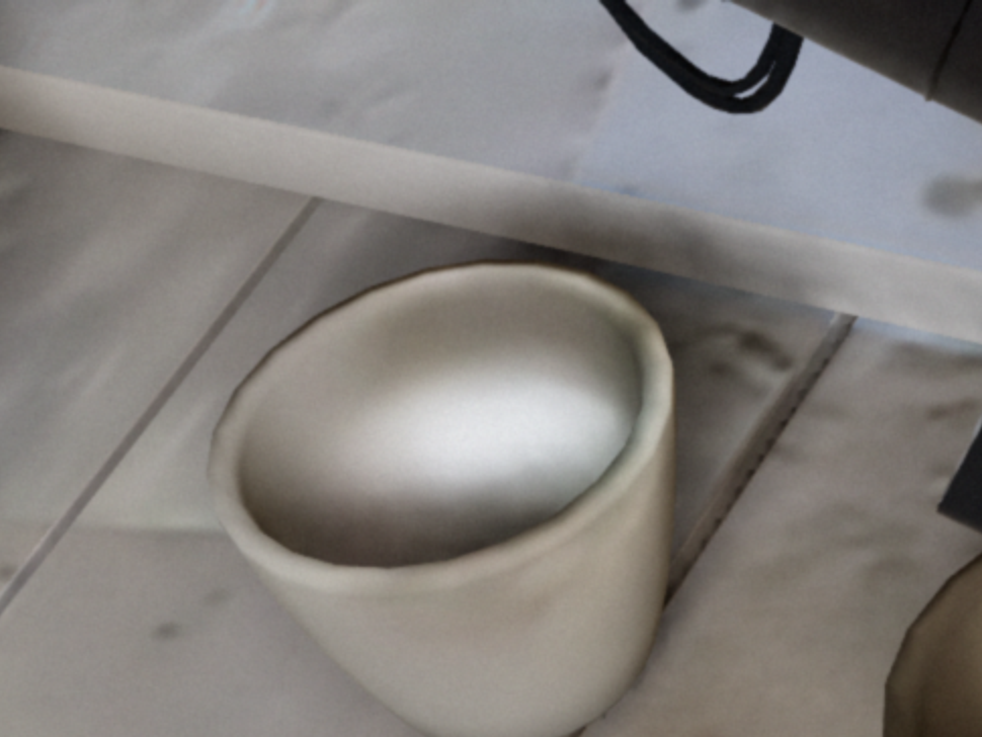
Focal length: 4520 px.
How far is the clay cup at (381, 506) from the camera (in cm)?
51.0
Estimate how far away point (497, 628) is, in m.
0.500
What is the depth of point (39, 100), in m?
0.635
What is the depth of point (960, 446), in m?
0.544
